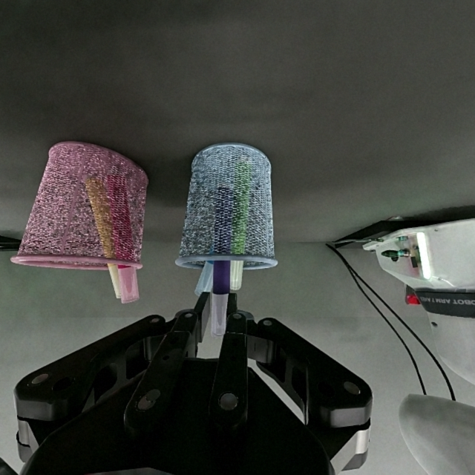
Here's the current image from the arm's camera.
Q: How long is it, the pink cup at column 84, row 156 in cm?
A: 13 cm.
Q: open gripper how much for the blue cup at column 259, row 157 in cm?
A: 7 cm.
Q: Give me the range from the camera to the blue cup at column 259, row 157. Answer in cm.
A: 17 cm.
